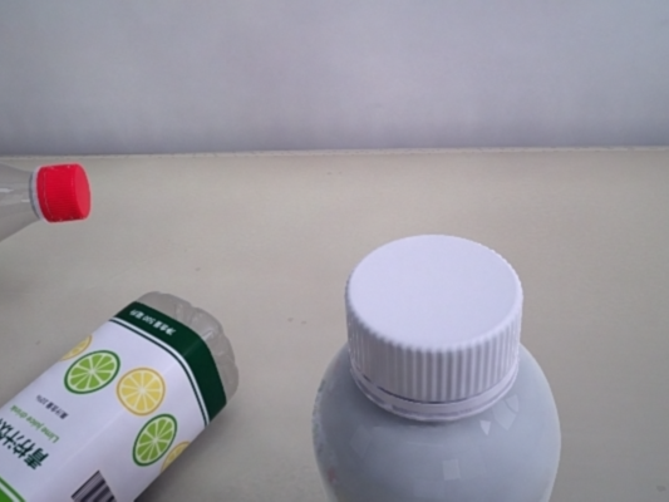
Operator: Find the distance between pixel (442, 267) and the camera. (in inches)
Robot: about 6.0 in
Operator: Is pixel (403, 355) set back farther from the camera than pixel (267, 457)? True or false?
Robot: false
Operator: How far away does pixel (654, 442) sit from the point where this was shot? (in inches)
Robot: about 12.2 in
